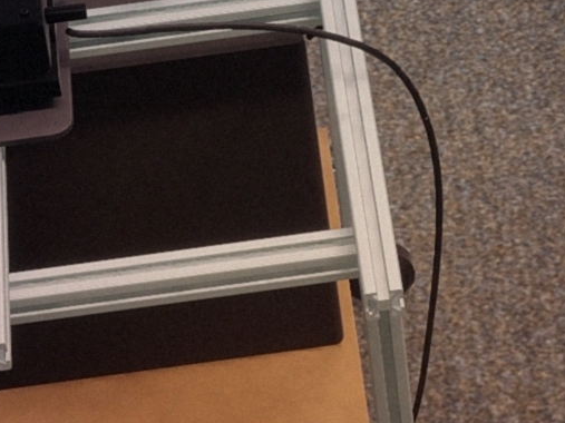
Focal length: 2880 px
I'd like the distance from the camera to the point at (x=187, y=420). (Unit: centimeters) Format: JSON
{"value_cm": 183}
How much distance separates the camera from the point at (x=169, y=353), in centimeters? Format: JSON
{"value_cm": 185}
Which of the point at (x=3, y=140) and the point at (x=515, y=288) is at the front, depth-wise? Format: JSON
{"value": "point at (x=3, y=140)"}
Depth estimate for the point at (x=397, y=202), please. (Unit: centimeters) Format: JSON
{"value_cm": 219}
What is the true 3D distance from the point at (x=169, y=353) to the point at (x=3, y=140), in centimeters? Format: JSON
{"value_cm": 36}
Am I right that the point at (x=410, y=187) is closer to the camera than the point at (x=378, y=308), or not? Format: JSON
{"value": false}
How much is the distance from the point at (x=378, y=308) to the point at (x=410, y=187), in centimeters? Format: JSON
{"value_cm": 77}
